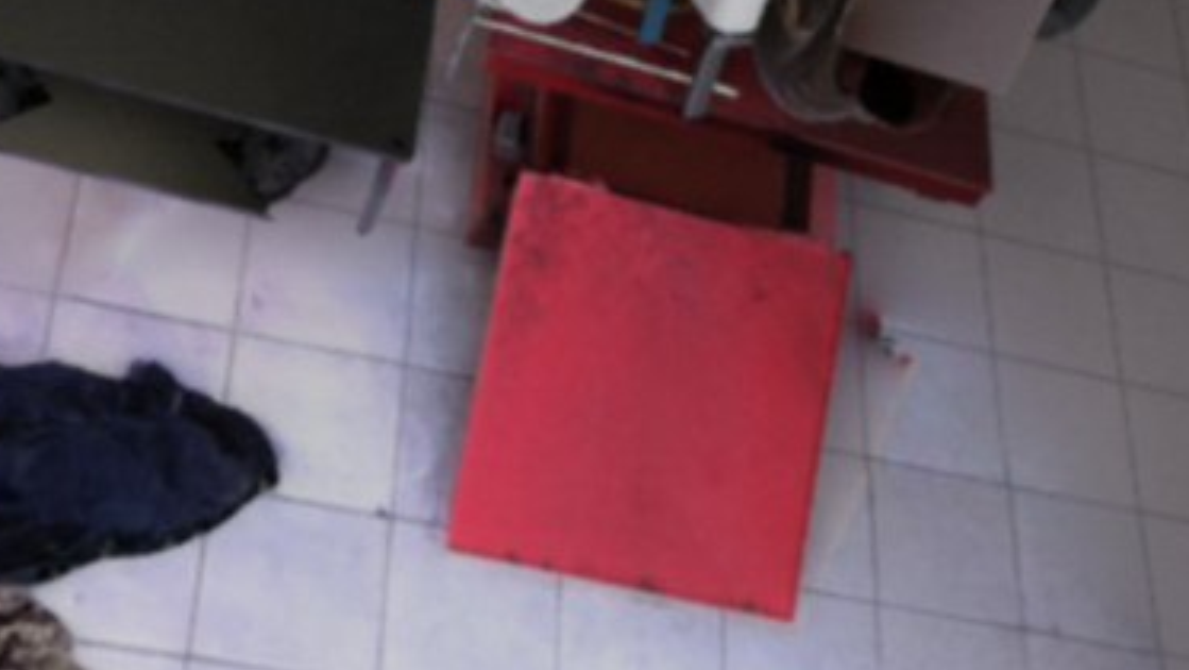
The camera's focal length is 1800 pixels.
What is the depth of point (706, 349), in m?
2.116
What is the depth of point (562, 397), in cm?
206.1
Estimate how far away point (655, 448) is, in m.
2.086
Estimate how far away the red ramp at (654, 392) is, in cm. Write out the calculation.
True size ≈ 45.2 cm
Endpoints: (615, 586), (692, 211)
Size in the image = √((692 − 615)² + (586 − 211)²) = 383 px
Depth = focal length × true size / size in the image = 1800 × 45.2 / 383 = 212.4 cm
